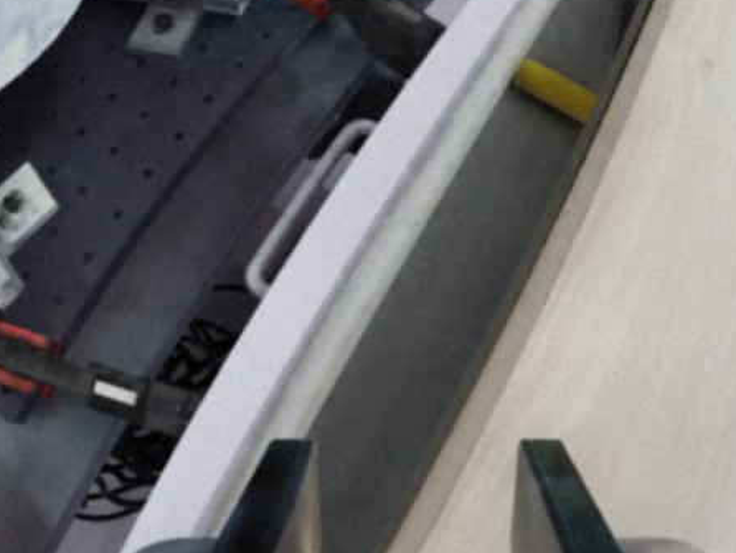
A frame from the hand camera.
Checking: how far is the spot at (48, 70) from the spot at (114, 169)? Give it in centimeters.

8.9 cm

Which is the more distant of the spot at (542, 349) and the spot at (12, 98)?

the spot at (12, 98)

Relative to the camera, is the spot at (627, 350) nearer than the spot at (114, 169)?

yes

